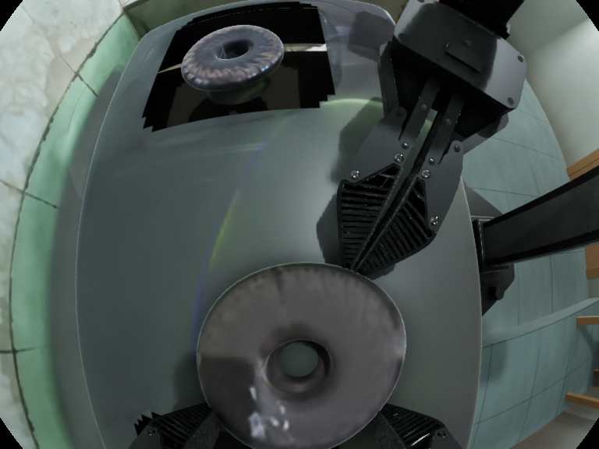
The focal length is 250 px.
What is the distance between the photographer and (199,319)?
0.15 metres

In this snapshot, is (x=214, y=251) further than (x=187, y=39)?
No

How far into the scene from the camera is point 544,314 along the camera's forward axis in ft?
2.98

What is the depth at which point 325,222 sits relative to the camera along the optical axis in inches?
6.27

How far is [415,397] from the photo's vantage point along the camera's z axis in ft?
0.42

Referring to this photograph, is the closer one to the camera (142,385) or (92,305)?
(142,385)

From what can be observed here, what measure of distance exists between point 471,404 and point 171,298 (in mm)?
246

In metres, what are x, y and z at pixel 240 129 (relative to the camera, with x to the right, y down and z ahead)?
(-0.046, -0.075, 0.180)

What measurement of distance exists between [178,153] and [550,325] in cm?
164.9

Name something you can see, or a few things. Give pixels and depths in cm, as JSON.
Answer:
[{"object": "shiny ring", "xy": [282, 404], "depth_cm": 10.9}]

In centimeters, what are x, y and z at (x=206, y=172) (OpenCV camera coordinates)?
(-7.0, -3.9, 17.3)

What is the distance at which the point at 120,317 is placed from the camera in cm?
15.4

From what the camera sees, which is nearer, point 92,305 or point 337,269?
point 337,269

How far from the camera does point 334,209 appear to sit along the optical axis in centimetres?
16.2

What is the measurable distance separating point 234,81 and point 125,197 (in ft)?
0.48

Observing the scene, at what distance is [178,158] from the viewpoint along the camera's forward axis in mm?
179

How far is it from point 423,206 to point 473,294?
9.6 cm

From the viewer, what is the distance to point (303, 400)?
0.11m
